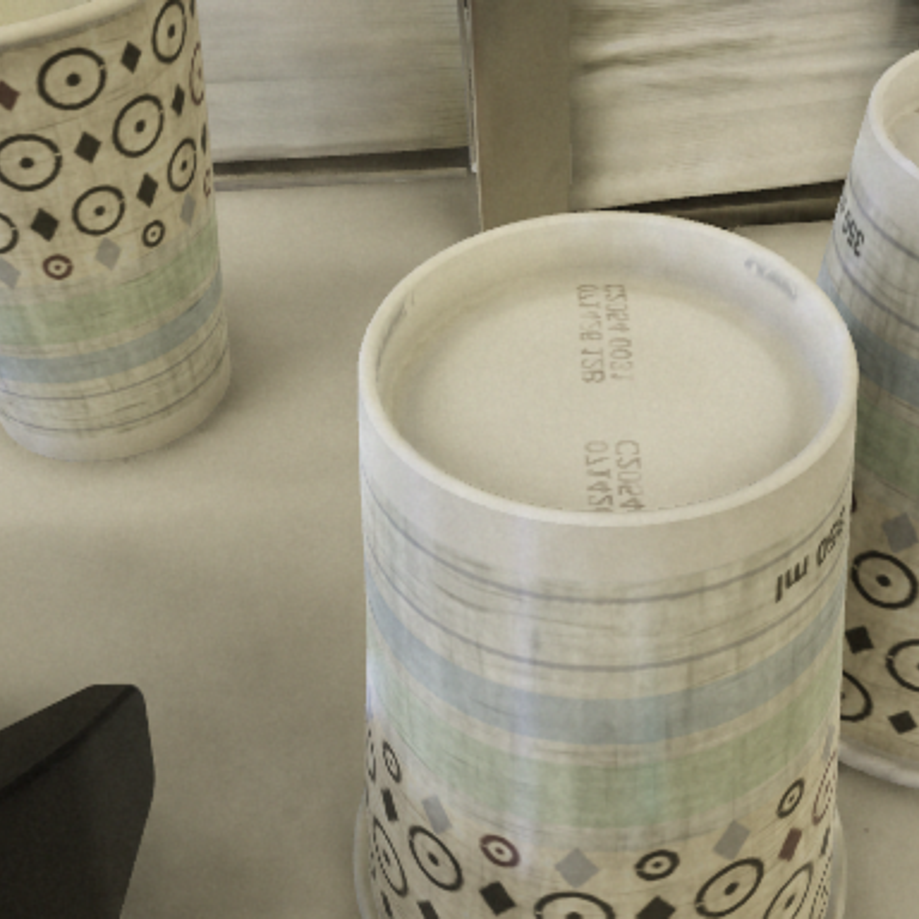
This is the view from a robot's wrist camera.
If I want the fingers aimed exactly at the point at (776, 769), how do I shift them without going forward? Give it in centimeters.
right 2.1 / down 3.5
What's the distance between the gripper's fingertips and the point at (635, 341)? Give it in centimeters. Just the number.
7.2
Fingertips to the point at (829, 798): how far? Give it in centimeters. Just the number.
9.6
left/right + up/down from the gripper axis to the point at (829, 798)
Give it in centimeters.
right 3.4 / down 5.3
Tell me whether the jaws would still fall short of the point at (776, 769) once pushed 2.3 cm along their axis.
Yep
